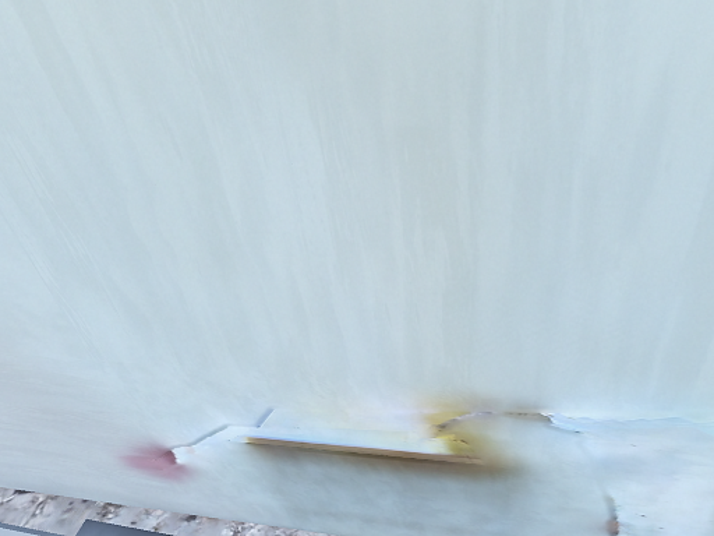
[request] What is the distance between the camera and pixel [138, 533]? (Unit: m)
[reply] 2.71
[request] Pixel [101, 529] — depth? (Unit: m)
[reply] 2.75
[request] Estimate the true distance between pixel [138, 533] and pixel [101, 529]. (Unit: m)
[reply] 0.23
